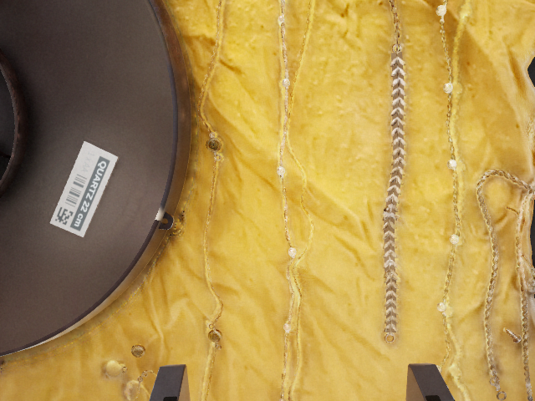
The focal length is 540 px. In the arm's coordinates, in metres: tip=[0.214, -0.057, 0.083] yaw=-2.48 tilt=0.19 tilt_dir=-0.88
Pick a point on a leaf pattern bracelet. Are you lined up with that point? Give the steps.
Leaf pattern bracelet: at (389, 274)
Going straight down, the gripper lands at: (287, 308)
Error right in the image ≈ 0.046 m
Error up in the image ≈ 0.015 m
Image right, in the arm's axes = (cos(yaw), sin(yaw)) = (cos(-2.48), sin(-2.48)) = (-0.789, -0.614)
Image up, in the arm's axes = (-sin(yaw), cos(yaw)) = (0.614, -0.789)
Move = error right × image right + error up × image up = 0.046 × (-0.789, -0.614) + 0.015 × (0.614, -0.789) = (-0.027, -0.040) m
New position = tip + move = (0.214, -0.057) + (-0.027, -0.040) = (0.187, -0.097) m
Distance to move = √((-0.027)² + (-0.040)²) = 0.048 m
Lined up (within 0.02 m)? 0.048 ≥ 0.02, so no
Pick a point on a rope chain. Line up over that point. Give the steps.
Rope chain: at (519, 230)
Going straight down, the gripper lands at: (287, 308)
Error right in the image ≈ 0.100 m
Error up in the image ≈ 0.035 m
Image right, in the arm's axes = (cos(yaw), sin(yaw)) = (cos(-2.48), sin(-2.48)) = (-0.789, -0.614)
Image up, in the arm's axes = (-sin(yaw), cos(yaw)) = (0.614, -0.789)
Move = error right × image right + error up × image up = 0.100 × (-0.789, -0.614) + 0.035 × (0.614, -0.789) = (-0.057, -0.089) m
New position = tip + move = (0.214, -0.057) + (-0.057, -0.089) = (0.157, -0.146) m
Distance to move = √((-0.057)² + (-0.089)²) = 0.106 m
Lined up already (within 0.02 m)? 0.106 ≥ 0.02, so no
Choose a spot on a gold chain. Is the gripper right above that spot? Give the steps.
Gold chain: at (446, 87)
Going straight down, the gripper lands at: (287, 308)
Error right in the image ≈ 0.066 m
Error up in the image ≈ 0.096 m
Image right, in the arm's axes = (cos(yaw), sin(yaw)) = (cos(-2.48), sin(-2.48)) = (-0.789, -0.614)
Image up, in the arm's axes = (-sin(yaw), cos(yaw)) = (0.614, -0.789)
Move = error right × image right + error up × image up = 0.066 × (-0.789, -0.614) + 0.096 × (0.614, -0.789) = (0.007, -0.116) m
New position = tip + move = (0.214, -0.057) + (0.007, -0.116) = (0.221, -0.173) m
Distance to move = √(0.007² + (-0.116)²) = 0.116 m
Lined up (within 0.02 m)? 0.116 ≥ 0.02, so no
